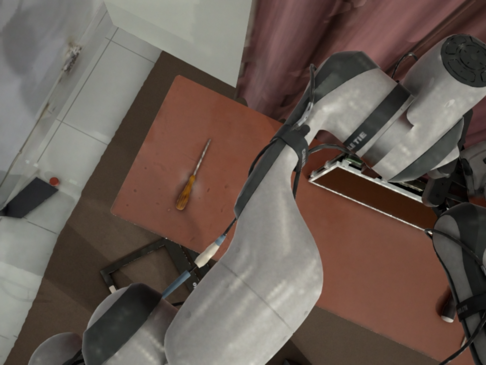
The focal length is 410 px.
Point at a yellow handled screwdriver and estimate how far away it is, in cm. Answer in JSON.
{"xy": [179, 204], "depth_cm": 109.7}
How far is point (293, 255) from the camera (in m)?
0.404
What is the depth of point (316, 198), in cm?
116.5
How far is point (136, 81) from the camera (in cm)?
163.9
